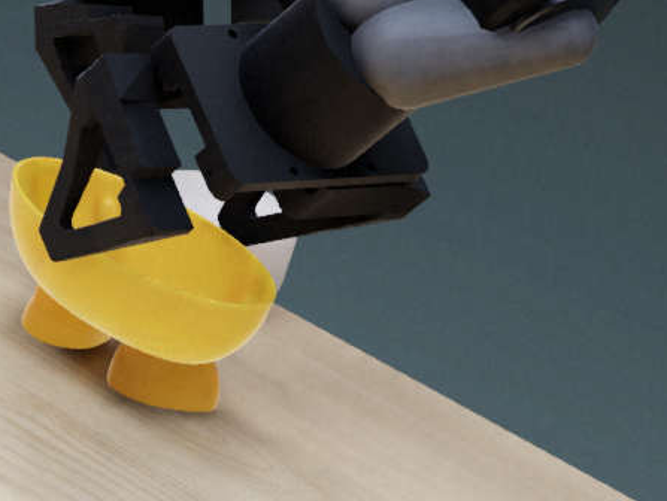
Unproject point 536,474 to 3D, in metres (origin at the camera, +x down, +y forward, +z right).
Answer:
(0.086, 1.616, 0.078)

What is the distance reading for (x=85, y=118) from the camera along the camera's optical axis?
1.497 meters

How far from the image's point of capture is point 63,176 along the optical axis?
1.524 meters

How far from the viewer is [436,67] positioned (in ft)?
4.780

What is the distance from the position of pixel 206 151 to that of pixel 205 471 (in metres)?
0.126

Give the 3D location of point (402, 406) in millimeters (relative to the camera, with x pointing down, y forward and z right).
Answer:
(61, 1641, 27)

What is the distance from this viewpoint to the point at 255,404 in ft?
5.244

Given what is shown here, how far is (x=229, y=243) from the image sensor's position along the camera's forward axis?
159.3 cm

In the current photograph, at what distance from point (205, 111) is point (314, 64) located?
1.65 inches

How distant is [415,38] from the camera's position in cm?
145.6

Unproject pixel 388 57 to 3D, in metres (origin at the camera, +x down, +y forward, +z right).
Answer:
(-0.067, 1.458, 0.019)

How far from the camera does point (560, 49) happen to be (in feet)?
4.767

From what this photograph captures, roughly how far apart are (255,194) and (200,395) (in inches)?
3.26

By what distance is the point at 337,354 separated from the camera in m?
1.672

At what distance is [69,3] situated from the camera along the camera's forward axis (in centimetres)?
168.4

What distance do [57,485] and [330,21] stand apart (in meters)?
0.189
